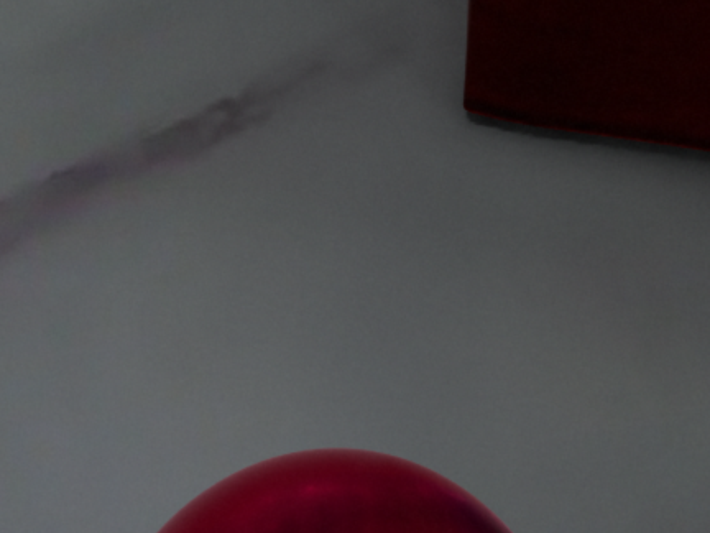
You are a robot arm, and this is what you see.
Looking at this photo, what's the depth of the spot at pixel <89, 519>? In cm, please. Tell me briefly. 33.9cm.
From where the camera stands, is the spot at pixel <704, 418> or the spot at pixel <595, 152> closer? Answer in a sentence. The spot at pixel <704, 418> sits closer.
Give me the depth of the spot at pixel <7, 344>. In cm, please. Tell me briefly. About 37.1cm.
